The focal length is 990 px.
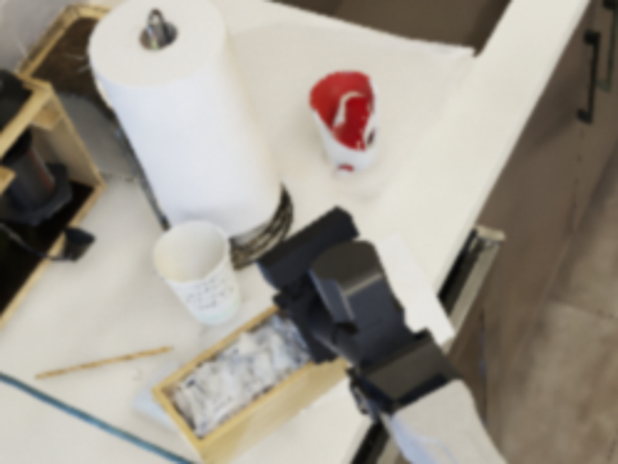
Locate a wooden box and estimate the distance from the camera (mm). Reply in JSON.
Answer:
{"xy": [309, 385], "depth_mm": 1008}

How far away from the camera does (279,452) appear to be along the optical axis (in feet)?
3.654

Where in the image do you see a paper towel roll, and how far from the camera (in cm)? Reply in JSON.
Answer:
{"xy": [187, 132], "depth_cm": 108.2}

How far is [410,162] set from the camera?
4.352 feet

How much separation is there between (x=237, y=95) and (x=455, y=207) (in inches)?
13.26

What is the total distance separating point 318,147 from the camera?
1.365 meters

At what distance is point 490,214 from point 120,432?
0.604 m

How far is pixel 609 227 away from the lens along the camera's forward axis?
2.238 m

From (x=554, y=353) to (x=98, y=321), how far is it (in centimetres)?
114.1

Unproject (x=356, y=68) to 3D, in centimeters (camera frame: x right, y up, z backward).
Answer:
(7.0, 23.5, -144.1)

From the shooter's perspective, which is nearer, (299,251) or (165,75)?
(299,251)

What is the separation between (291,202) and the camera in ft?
4.314

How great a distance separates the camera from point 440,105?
1373 mm

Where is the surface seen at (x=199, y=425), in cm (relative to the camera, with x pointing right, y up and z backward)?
(-10.4, -18.8, -97.5)

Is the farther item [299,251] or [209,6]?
[209,6]

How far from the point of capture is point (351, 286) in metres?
0.796

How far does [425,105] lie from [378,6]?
52.9 cm

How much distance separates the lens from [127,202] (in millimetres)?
1363
